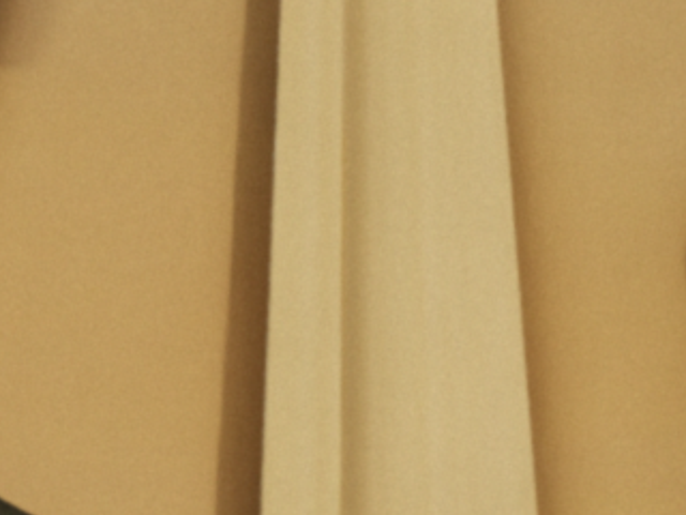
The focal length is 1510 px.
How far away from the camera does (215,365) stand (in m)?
0.130

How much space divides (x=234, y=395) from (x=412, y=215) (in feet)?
0.073

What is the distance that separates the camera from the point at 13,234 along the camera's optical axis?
13.9 centimetres

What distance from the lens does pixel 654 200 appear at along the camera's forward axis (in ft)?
0.463

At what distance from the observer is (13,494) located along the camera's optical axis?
0.401 feet

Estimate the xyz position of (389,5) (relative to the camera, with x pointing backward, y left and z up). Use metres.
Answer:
(-0.148, -0.005, 0.025)

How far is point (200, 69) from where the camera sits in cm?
15.2

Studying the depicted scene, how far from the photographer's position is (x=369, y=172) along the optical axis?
0.443 ft

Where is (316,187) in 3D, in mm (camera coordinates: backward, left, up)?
(-129, 2, 6)

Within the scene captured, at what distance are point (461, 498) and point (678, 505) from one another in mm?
19

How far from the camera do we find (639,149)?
0.476 ft

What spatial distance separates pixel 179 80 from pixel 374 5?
0.021m

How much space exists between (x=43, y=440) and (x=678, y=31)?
7.7 cm

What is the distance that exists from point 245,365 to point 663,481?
37mm

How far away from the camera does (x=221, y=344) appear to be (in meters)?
0.131

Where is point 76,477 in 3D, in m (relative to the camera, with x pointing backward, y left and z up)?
(-0.123, 0.022, -0.018)

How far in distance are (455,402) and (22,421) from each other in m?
0.037

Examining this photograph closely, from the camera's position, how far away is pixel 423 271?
12.8cm
